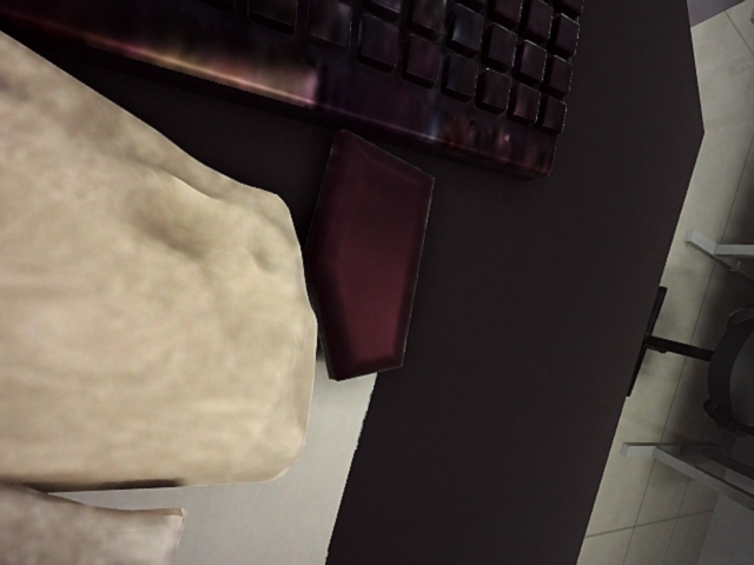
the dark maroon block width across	4.9 cm
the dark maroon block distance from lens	10.9 cm
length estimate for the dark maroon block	9.4 cm
